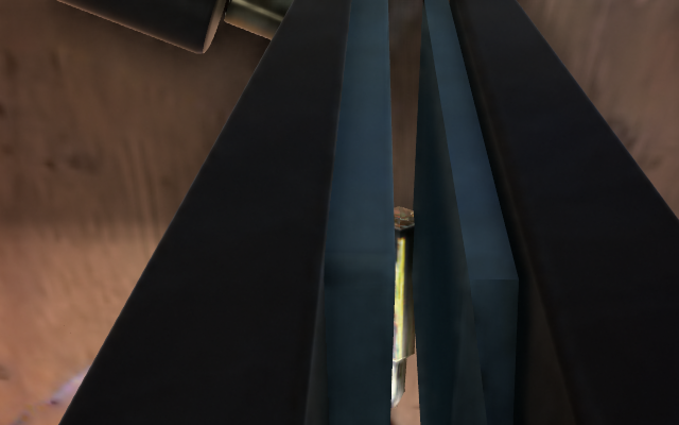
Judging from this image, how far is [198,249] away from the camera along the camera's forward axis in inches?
1.14

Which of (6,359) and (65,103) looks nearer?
(65,103)

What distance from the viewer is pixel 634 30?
71 millimetres

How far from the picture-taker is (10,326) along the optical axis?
9.9cm

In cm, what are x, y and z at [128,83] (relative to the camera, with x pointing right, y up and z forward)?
(-2.3, 1.4, 7.7)

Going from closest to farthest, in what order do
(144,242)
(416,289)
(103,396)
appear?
(103,396)
(416,289)
(144,242)

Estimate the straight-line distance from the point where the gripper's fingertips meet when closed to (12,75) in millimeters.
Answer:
43

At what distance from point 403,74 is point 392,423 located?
0.184 ft

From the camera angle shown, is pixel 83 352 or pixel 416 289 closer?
pixel 416 289

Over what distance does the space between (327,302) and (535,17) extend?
5.1cm

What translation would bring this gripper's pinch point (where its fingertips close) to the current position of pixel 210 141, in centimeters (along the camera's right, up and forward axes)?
(-2.0, 0.1, 1.2)

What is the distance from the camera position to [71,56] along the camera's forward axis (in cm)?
7.5

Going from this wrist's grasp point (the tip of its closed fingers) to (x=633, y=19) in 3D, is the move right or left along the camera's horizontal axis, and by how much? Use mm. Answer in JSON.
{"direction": "right", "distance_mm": 24}

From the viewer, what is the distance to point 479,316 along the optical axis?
0.029 m

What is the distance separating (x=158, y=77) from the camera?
7.6 cm

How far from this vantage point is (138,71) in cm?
7.6

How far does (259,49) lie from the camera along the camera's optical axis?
0.074 meters

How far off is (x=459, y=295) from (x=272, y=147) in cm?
1.2

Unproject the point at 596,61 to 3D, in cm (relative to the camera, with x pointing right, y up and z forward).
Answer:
(2.7, 1.6, 7.3)

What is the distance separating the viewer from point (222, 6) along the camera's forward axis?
0.068 metres

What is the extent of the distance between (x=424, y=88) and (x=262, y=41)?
2.4 centimetres

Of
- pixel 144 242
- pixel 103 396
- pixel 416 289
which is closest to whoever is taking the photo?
pixel 103 396

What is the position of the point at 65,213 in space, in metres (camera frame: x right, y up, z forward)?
(-0.034, 0.000, 0.087)

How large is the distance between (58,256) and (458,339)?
2.84 inches

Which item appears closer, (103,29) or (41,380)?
(103,29)

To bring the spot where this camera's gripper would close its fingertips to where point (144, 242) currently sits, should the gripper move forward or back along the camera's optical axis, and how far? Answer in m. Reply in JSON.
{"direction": "forward", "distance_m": 0.021}

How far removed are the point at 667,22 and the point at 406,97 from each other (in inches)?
1.06
